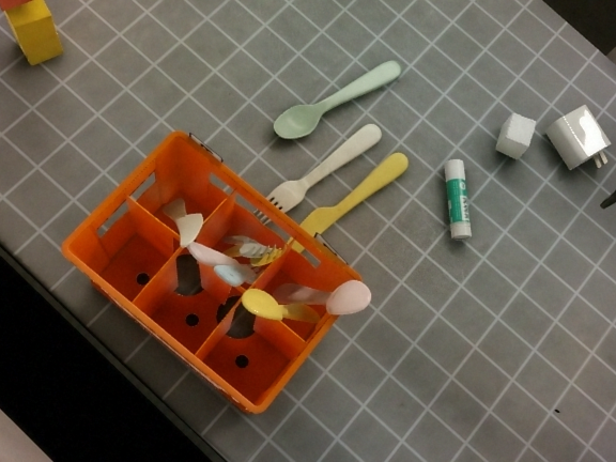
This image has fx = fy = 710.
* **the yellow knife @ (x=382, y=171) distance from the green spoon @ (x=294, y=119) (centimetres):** 10
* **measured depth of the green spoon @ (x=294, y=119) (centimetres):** 73
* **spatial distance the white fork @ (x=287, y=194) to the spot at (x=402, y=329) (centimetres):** 17
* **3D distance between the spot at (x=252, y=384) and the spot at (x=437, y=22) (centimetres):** 44
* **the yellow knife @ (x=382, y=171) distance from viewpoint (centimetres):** 73
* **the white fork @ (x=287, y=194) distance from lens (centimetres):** 70
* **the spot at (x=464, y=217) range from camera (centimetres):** 71
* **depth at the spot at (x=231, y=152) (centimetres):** 72
